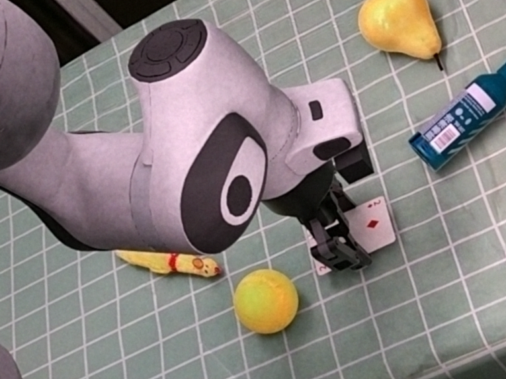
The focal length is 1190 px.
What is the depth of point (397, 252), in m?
1.169
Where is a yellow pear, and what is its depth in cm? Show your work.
Position in the image: (402, 22)
Opposite edges: (363, 4), (437, 31)
Apparent size = √((437 − 363)² + (31 − 4)²) = 79 px
Physical size ≈ 8.3 cm
Depth = focal length × physical size / apparent size = 1190 × 8.3 / 79 = 125.0 cm
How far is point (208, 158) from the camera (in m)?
0.894
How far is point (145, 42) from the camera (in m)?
0.924
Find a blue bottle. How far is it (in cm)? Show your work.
Position in the image: (444, 131)
Opposite edges: (456, 95), (485, 126)
Apparent size = √((485 − 456)² + (126 − 95)²) = 42 px
Physical size ≈ 4.2 cm
Depth = focal length × physical size / apparent size = 1190 × 4.2 / 42 = 119.0 cm
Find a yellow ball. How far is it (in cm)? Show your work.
Position in the image: (276, 299)
Opposite edges: (234, 301), (298, 301)
Apparent size = 298 − 234 = 64 px
Physical size ≈ 6.3 cm
Depth = focal length × physical size / apparent size = 1190 × 6.3 / 64 = 117.1 cm
